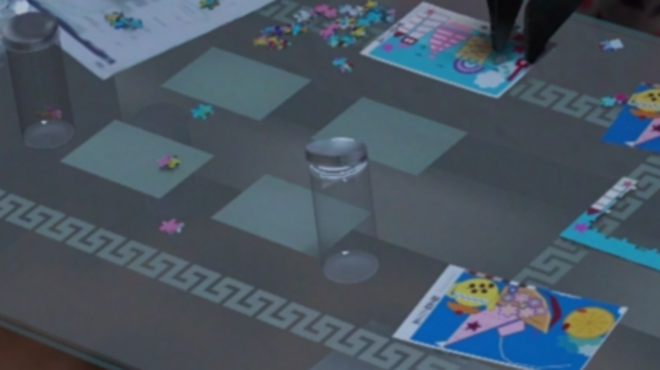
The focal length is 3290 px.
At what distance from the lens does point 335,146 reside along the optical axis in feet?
9.13

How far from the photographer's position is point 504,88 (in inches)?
120.68

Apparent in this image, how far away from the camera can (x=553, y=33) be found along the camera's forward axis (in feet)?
10.07

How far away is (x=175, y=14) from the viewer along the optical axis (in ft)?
10.61

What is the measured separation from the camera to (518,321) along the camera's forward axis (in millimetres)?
2771

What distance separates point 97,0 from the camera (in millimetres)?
3272

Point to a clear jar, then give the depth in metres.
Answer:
(338,194), 2.782 metres

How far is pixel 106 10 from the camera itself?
3.25 m

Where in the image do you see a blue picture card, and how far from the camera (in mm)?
[495,329], 2765 mm

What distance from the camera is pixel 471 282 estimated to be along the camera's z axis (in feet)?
9.26
